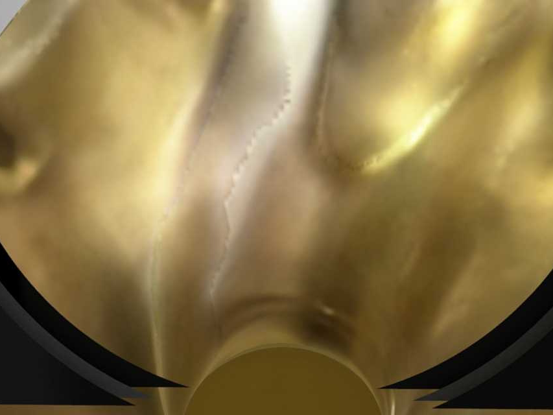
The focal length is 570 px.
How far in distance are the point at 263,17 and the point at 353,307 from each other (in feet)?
0.192

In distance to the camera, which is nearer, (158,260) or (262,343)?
(158,260)

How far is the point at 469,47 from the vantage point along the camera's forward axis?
0.301 feet

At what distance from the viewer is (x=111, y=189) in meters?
0.092

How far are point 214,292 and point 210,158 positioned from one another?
28 mm

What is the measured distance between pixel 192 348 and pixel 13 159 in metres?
0.054

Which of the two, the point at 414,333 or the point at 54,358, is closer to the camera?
the point at 54,358

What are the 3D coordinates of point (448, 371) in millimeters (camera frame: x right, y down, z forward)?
(5, 5, 17)

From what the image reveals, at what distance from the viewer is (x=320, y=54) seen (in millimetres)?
99

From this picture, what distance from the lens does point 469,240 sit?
0.088m

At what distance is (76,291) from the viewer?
0.272 ft

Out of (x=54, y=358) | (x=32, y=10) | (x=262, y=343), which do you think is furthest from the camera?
(x=262, y=343)

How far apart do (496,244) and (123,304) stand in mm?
58

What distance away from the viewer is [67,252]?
0.084m

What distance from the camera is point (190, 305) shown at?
109 mm

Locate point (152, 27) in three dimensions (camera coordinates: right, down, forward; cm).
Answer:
(-2.1, -3.0, 9.5)

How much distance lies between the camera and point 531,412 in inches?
2.52

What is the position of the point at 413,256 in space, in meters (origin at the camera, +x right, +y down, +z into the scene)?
(0.024, 0.008, 0.098)

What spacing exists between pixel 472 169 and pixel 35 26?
0.071 metres

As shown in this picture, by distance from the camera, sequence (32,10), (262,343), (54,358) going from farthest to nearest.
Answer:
(262,343), (32,10), (54,358)

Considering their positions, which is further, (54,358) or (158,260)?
(158,260)

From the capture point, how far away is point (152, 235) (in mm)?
98

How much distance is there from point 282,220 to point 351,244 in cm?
1.4
